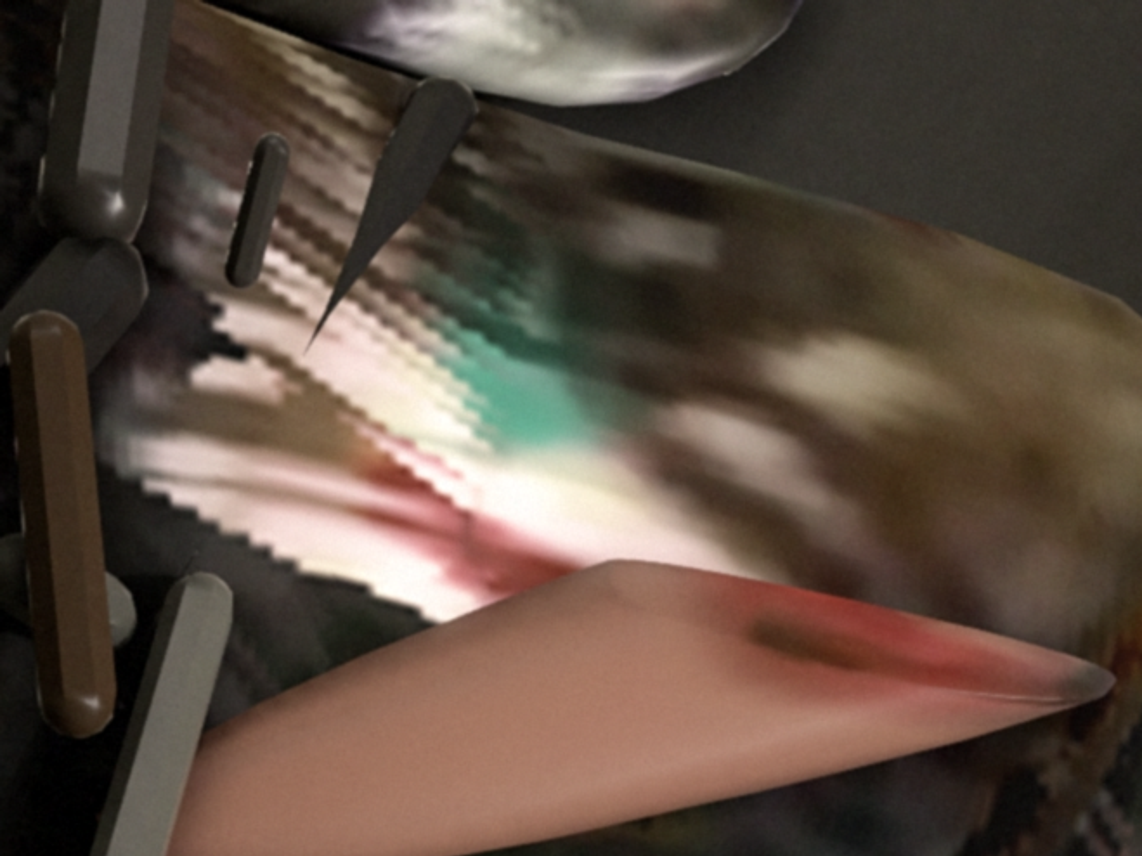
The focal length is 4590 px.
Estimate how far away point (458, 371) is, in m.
0.401
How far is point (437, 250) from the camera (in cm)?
40.6
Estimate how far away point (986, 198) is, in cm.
45.1
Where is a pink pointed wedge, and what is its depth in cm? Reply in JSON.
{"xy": [621, 676], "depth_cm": 38.5}
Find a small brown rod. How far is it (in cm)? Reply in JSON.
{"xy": [70, 505], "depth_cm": 36.9}
